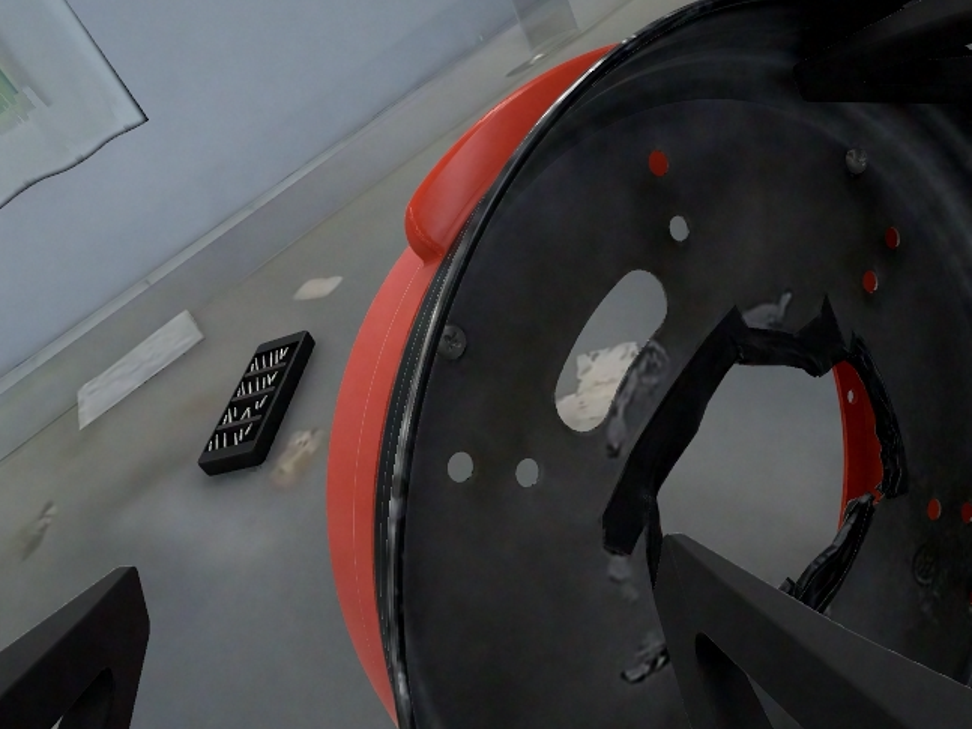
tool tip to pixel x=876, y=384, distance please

16.8 centimeters.

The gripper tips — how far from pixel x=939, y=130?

19.8 centimeters.

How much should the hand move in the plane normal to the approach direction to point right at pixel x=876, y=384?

Right: 14.1 centimeters; down: 1.5 centimeters.

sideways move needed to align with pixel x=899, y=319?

Right: 15.2 centimeters.

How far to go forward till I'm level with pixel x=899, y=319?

10.3 centimeters.

